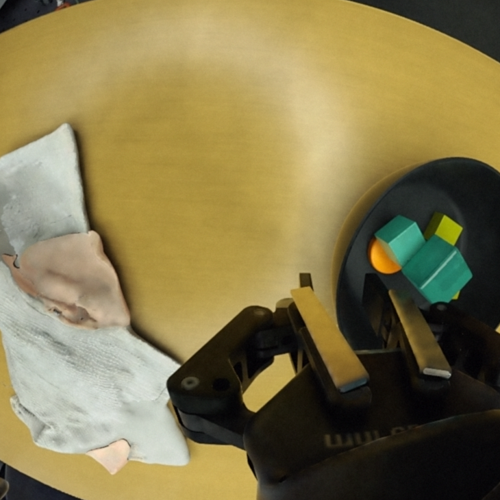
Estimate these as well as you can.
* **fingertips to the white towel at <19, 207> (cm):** 27.6
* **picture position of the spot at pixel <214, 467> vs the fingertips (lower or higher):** lower
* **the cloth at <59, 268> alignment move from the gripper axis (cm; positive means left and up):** 21.8, 0.5
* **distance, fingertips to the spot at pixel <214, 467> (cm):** 35.4
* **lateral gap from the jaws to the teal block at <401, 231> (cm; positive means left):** -5.0
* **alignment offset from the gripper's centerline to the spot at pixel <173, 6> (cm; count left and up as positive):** 12.1, 21.2
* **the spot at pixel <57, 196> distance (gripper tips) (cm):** 23.6
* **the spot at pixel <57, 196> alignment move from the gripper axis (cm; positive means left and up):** 22.5, 6.2
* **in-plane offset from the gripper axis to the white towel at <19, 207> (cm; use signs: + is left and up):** 26.9, 5.9
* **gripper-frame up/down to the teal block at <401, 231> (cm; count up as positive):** 2.8
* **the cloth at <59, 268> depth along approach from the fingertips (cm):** 1.2
